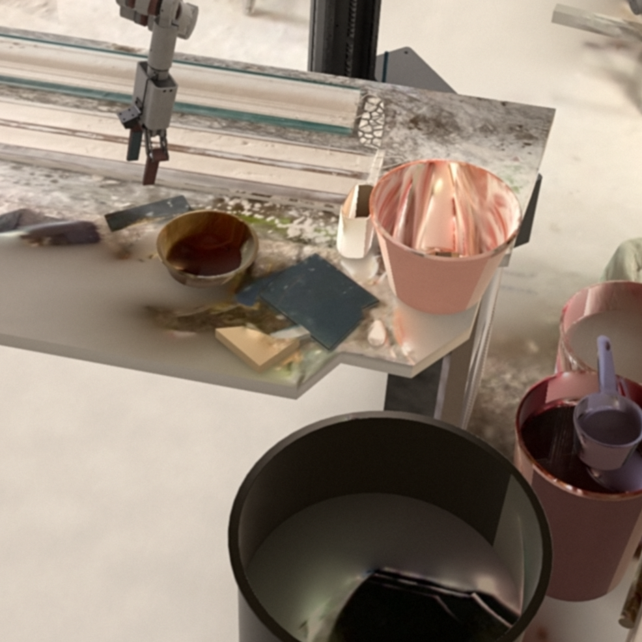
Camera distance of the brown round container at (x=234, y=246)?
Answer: 2.49 meters
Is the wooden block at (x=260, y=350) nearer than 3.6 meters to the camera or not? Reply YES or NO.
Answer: YES
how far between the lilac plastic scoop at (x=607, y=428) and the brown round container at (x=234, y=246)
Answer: 0.79 meters
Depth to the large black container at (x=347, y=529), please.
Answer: 2.44 meters
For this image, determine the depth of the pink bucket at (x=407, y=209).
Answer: 2.47 meters
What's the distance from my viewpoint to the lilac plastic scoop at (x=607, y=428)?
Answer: 2.68 meters
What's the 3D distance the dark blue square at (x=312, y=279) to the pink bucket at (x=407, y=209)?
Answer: 0.21 meters
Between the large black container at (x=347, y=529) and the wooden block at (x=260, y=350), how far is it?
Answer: 0.37 meters
